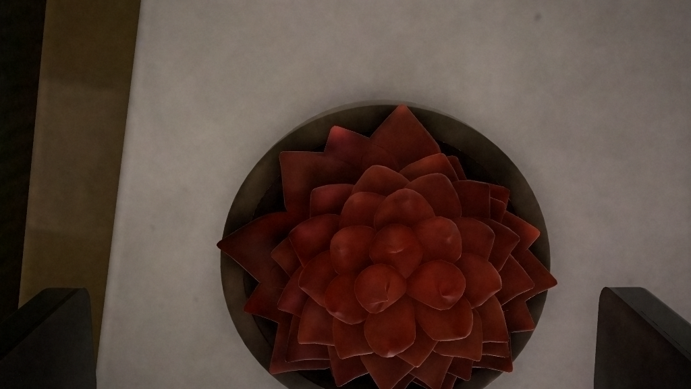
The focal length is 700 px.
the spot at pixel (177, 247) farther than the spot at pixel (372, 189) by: 67mm.
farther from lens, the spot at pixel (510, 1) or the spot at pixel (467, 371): The spot at pixel (510, 1).
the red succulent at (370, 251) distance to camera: 114mm.
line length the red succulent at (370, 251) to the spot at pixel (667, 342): 45mm.
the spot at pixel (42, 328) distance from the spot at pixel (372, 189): 54mm.
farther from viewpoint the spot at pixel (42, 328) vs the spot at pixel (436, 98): The spot at pixel (436, 98).
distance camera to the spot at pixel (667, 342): 93mm.
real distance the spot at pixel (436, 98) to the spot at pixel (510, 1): 29mm.
